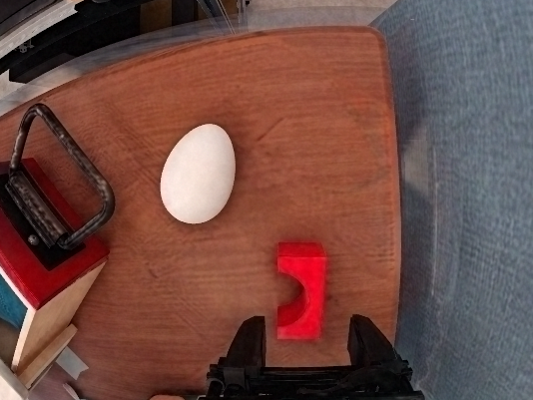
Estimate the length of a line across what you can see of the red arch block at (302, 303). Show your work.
Actual size ≈ 6.4 cm
Edge pixels: (302, 242), (302, 339)
Apparent size = 339 - 242 = 97 px
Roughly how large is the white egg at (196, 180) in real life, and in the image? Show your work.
Actual size ≈ 5.6 cm
Edge pixels: (183, 221), (215, 124)
Apparent size = √((215 - 183)² + (221 - 124)²) = 102 px
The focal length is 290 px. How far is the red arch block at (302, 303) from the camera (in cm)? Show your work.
Distance from the camera = focal length · actual size / apparent size = 290 · 6.4 / 97 = 19.1 cm
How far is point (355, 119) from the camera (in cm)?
17.6
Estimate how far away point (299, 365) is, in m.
0.221
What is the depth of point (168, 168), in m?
0.144
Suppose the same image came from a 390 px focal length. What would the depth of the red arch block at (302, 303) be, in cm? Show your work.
Distance from the camera = focal length · actual size / apparent size = 390 · 6.4 / 97 = 25.7 cm
